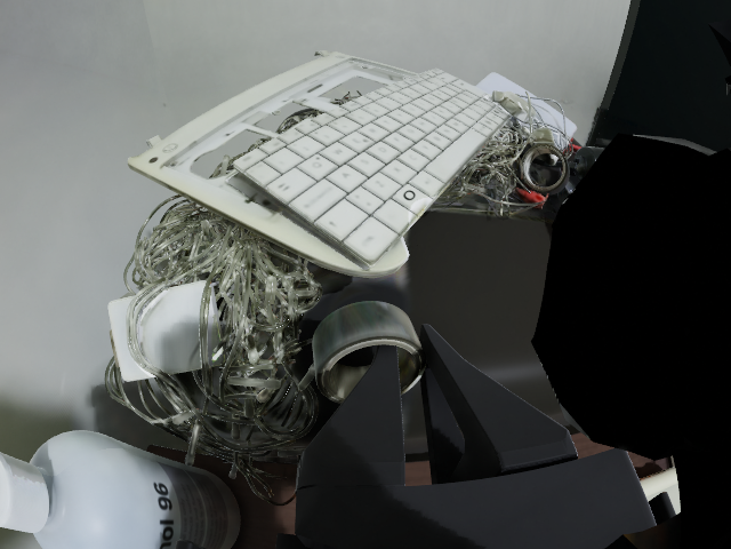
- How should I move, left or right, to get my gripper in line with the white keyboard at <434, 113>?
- right
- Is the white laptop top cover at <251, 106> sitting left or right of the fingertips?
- left
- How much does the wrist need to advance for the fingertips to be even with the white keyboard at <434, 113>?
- 6.1 in
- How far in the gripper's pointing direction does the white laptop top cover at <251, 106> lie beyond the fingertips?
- 6.2 in
